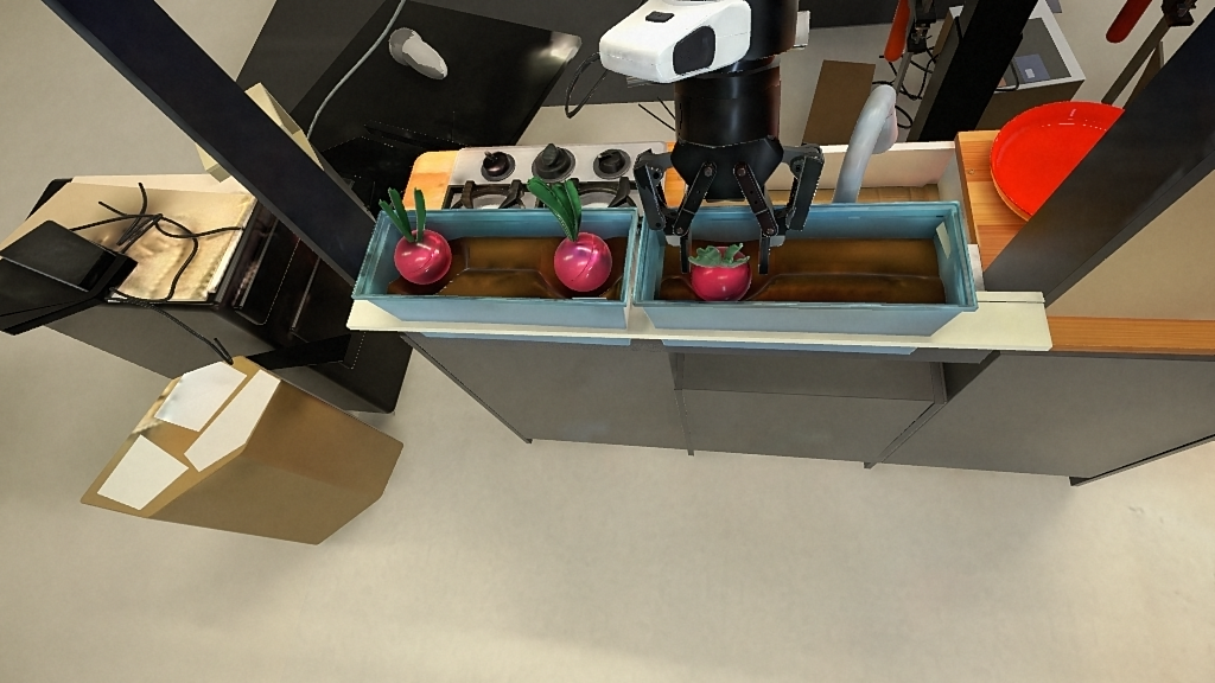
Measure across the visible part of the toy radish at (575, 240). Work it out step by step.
Actual size ≈ 10.2 cm
Edges: (556, 183), (592, 290)
Size in the image = √((592 − 556)² + (290 − 183)²) = 113 px
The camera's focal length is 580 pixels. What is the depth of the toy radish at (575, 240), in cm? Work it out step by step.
Depth = focal length × actual size / size in the image = 580 × 10.2 / 113 = 52.4 cm
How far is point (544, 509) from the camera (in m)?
1.16
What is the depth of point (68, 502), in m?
1.35
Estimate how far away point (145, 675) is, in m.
1.15
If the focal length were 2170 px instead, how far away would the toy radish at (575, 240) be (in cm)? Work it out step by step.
Depth = focal length × actual size / size in the image = 2170 × 10.2 / 113 = 195.9 cm
